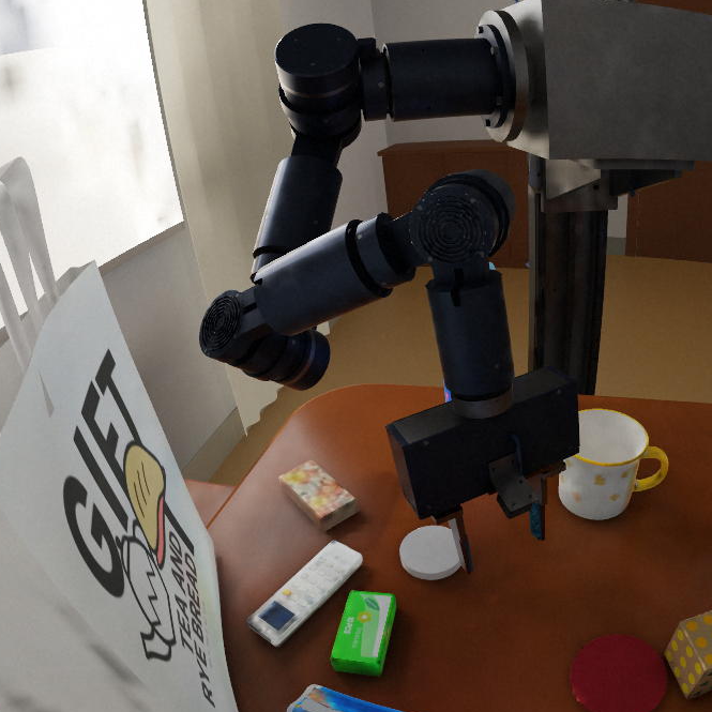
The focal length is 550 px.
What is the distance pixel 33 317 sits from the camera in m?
0.34

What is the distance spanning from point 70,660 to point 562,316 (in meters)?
0.98

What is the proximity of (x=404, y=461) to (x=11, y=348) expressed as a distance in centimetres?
29.4

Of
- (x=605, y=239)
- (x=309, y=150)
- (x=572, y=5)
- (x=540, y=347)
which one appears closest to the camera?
(x=572, y=5)

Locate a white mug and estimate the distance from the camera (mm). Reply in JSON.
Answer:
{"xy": [602, 493], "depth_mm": 528}

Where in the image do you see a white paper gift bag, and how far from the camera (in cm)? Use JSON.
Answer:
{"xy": [109, 639], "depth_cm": 22.5}

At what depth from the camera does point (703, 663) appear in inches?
12.60

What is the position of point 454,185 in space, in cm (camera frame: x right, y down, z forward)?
(6.8, -12.1, 36.8)

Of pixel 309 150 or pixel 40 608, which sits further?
pixel 309 150

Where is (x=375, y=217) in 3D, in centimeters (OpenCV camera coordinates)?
(1.5, -11.3, 43.5)

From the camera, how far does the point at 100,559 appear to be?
27.4 centimetres

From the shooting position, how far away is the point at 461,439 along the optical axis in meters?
0.41

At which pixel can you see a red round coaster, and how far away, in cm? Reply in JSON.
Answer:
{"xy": [629, 667], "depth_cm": 38.2}

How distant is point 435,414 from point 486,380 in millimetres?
59

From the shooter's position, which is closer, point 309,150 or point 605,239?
point 309,150

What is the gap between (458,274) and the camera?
398 millimetres

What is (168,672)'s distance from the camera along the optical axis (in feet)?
0.95

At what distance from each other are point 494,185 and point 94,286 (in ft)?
1.09

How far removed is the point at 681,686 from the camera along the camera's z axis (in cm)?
34.9

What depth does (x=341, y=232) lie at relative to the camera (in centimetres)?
44.1

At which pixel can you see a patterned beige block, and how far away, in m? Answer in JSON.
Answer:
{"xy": [707, 645], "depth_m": 0.333}
